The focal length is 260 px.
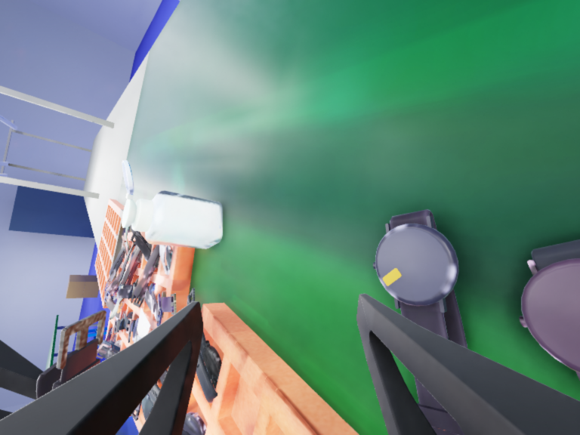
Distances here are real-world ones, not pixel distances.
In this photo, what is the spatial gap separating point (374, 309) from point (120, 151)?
172.5cm

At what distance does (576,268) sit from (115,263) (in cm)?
89.7

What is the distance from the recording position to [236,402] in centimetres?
26.3

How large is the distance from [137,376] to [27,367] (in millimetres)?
148

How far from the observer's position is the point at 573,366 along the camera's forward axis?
102mm

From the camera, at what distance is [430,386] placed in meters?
0.062

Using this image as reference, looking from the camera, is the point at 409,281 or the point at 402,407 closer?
the point at 402,407

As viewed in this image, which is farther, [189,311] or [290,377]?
[290,377]

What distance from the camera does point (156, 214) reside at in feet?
1.058

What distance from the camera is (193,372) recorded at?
0.317 ft

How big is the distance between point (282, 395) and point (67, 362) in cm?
13.8

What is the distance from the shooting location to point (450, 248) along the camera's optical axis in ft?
0.437

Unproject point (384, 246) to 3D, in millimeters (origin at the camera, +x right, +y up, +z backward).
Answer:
(57, -18, -159)

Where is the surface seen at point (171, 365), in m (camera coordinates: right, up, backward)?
(-0.041, -0.051, -0.092)

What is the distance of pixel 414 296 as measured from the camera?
0.469ft

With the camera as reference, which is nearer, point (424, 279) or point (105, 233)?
point (424, 279)

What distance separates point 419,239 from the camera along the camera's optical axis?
144mm

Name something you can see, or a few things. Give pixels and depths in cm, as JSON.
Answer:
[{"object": "white bottle", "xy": [149, 217], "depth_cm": 32.1}, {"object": "dark wristwatch", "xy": [423, 295], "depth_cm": 13.9}]
